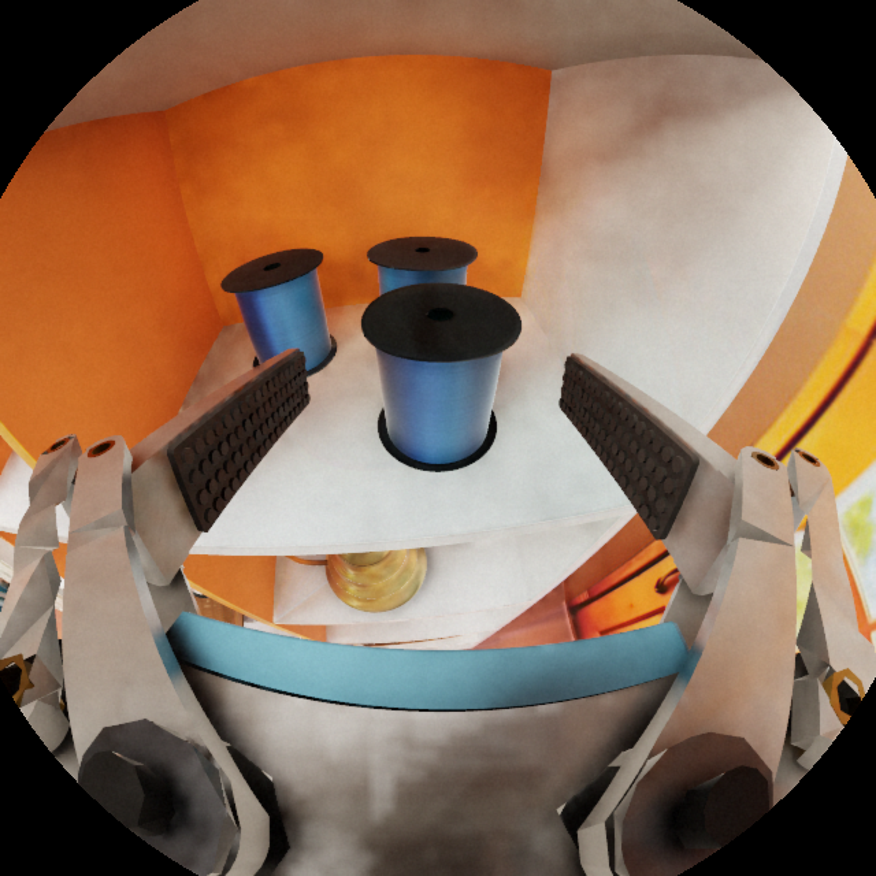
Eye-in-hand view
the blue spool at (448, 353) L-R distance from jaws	right 0.6 centimetres
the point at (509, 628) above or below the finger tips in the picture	below
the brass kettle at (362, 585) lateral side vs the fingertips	left
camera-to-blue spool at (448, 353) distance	16.2 centimetres
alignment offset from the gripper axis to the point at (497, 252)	right 6.9 centimetres, then up 6.3 centimetres
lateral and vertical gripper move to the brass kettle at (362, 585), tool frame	left 9.3 centimetres, then down 30.8 centimetres
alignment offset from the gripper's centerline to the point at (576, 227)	right 12.1 centimetres, then up 8.6 centimetres
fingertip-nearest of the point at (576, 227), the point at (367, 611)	the point at (576, 227)
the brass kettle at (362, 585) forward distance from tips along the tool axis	13.5 centimetres
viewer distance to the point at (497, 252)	35.1 centimetres
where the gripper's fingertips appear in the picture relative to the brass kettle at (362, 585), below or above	above
